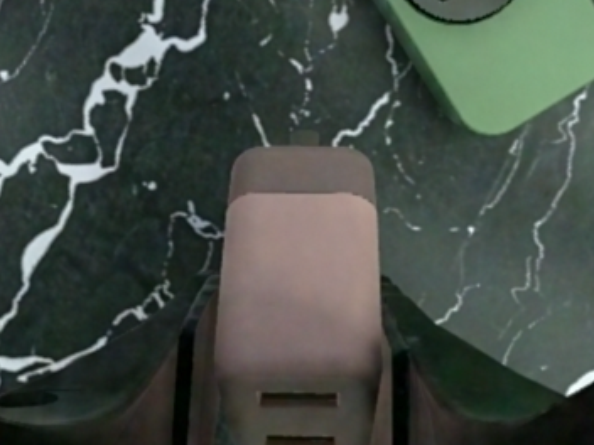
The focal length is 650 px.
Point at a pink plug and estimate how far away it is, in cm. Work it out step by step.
Position in the image: (279, 240)
Endpoints: (219, 292), (379, 296)
Apparent size = √((379 - 219)² + (296 - 292)²) = 160 px
Real size ≈ 2.5 cm
Distance = focal length · real size / apparent size = 650 · 2.5 / 160 = 10.2 cm
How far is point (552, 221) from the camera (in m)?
0.21
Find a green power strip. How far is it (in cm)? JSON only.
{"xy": [537, 37], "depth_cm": 17.4}
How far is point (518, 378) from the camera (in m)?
0.08
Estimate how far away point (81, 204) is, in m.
0.22
